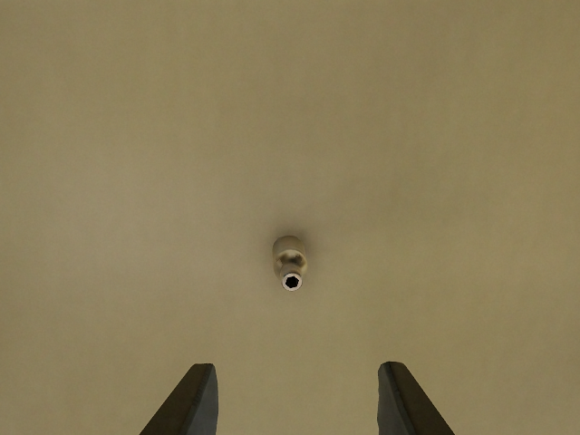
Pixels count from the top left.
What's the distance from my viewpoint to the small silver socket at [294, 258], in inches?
Approximately 5.5 inches.
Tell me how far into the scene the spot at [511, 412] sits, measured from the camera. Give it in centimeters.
I'd say 19.4 centimeters.
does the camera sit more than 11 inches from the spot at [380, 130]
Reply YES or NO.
NO
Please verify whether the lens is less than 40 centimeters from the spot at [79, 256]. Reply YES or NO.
YES
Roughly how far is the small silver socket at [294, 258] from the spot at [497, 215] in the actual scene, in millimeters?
Around 78 millimeters, point to point.
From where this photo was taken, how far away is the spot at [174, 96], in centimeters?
Approximately 13.4 centimeters.
